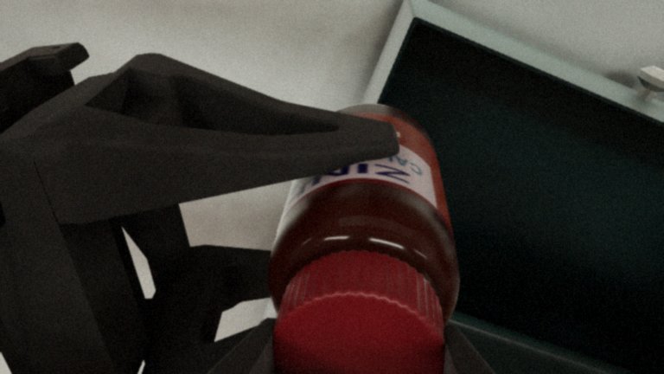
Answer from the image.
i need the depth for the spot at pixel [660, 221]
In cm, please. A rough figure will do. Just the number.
30
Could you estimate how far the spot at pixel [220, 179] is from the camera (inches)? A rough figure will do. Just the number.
5
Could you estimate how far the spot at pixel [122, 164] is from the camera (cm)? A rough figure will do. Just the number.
11
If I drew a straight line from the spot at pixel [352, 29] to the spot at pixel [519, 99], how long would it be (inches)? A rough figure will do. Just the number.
3
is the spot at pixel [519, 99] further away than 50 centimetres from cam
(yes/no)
No.
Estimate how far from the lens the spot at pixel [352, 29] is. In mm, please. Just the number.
265
